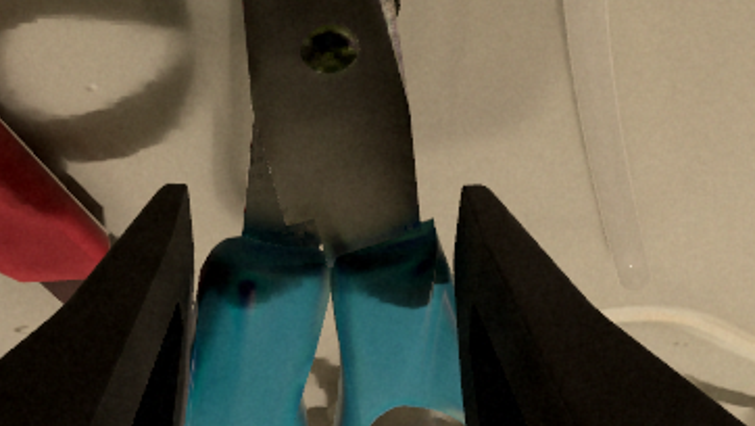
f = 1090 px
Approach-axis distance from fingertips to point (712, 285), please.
7.1 centimeters
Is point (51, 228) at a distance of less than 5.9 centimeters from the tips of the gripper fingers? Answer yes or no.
No
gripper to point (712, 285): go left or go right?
Right
